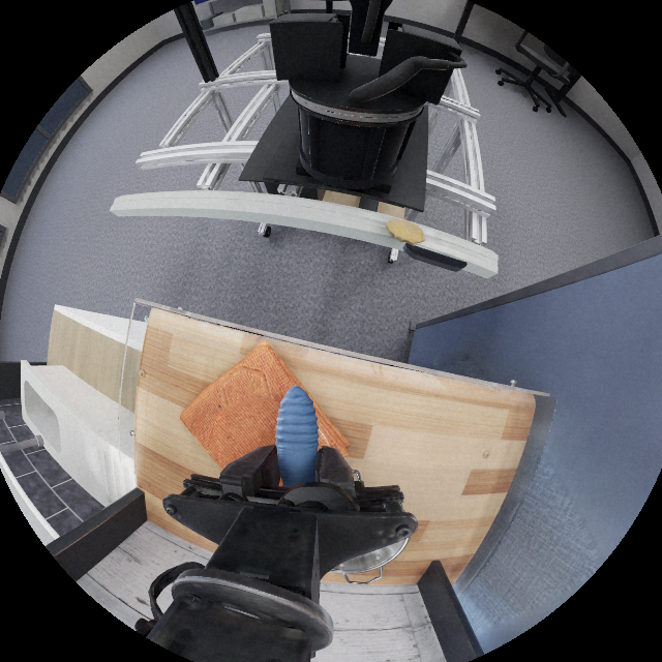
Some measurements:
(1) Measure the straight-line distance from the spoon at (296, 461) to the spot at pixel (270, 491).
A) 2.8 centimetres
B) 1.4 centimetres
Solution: A)
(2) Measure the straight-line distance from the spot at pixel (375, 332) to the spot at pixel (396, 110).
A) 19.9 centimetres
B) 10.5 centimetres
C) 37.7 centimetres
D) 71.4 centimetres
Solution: D)
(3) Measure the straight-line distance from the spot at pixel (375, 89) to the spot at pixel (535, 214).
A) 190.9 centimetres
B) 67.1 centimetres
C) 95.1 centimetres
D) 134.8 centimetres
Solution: D)
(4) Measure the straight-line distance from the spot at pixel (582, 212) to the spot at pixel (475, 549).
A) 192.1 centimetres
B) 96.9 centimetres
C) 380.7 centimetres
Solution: A)
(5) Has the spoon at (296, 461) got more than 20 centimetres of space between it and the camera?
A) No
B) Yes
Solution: A)
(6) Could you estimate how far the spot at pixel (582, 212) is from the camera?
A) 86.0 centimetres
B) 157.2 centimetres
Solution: A)
